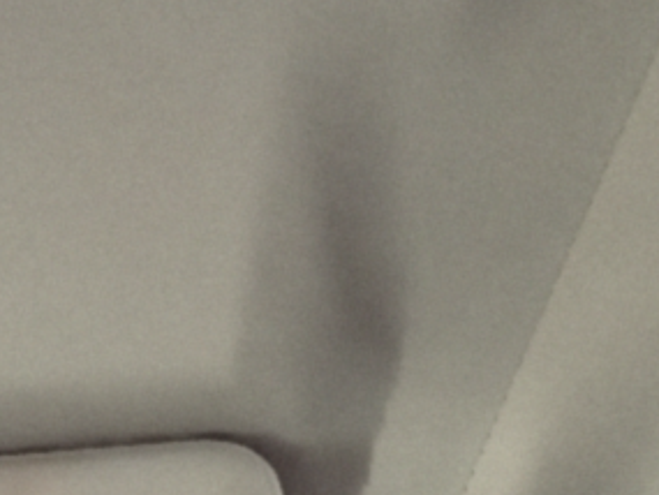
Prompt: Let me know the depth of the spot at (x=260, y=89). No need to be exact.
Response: About 0.11 metres

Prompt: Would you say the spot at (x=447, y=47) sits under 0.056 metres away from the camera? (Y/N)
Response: N

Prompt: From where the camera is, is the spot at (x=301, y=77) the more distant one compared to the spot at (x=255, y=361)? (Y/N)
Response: N

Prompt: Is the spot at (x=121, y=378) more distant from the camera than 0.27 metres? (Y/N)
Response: N

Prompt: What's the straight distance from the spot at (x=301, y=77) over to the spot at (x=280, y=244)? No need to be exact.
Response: About 0.03 metres

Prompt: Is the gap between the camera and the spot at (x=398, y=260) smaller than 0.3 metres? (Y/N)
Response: Y

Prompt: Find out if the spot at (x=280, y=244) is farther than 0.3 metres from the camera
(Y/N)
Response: N

